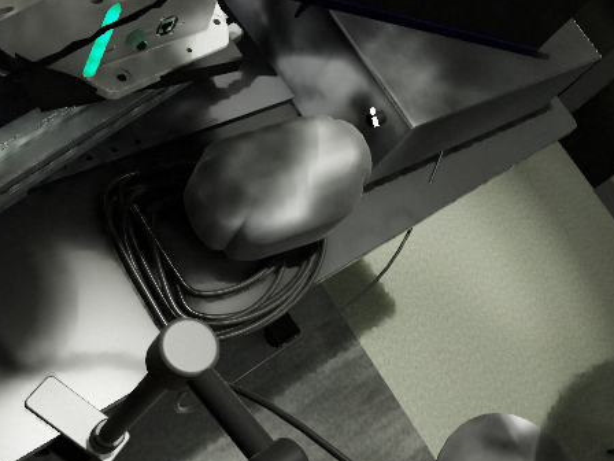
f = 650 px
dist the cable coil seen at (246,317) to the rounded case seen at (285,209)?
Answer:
10.4 cm
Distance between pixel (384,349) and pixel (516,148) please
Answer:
96.5 cm
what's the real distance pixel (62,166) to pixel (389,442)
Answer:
129.1 cm
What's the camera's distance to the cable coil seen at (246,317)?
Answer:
57.2 cm
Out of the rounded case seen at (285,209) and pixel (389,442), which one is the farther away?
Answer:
pixel (389,442)
